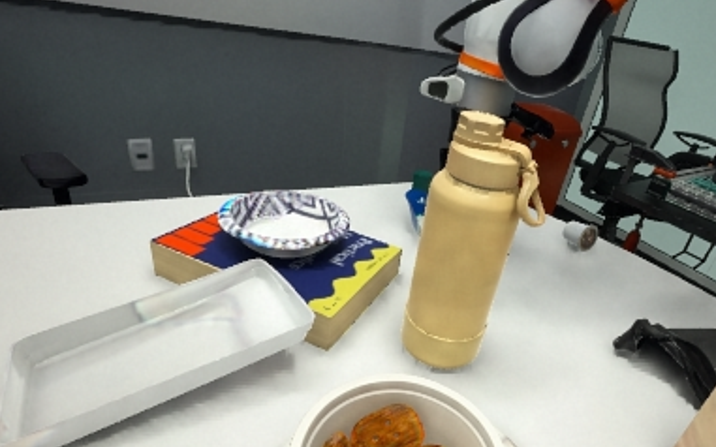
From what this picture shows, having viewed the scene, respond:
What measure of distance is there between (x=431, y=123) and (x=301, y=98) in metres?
0.70

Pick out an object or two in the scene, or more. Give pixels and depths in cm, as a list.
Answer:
- chair (638, 64): 191.6 cm
- white plastic tray (170, 355): 41.3 cm
- beige water bottle (435, 331): 42.7 cm

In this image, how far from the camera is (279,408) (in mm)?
397

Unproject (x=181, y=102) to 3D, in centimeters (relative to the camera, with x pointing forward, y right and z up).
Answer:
(170.6, -60.1, 42.6)

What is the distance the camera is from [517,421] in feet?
1.28

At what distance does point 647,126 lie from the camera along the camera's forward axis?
6.637 ft

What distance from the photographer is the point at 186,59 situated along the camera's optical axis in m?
1.65

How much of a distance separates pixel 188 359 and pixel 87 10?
146.2 cm

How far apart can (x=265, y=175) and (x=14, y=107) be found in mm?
787

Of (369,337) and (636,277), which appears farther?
(636,277)

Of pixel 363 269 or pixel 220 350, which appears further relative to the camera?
pixel 363 269

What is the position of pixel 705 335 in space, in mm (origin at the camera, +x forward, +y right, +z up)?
(509, 477, -153)

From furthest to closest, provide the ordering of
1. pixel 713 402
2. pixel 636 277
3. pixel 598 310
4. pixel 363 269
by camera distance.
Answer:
1. pixel 636 277
2. pixel 598 310
3. pixel 363 269
4. pixel 713 402

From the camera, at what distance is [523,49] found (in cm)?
43.8

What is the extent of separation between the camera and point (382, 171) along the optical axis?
2230mm

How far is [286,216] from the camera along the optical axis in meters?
0.61

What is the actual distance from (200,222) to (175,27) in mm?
1257

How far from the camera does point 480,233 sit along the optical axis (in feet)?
1.21
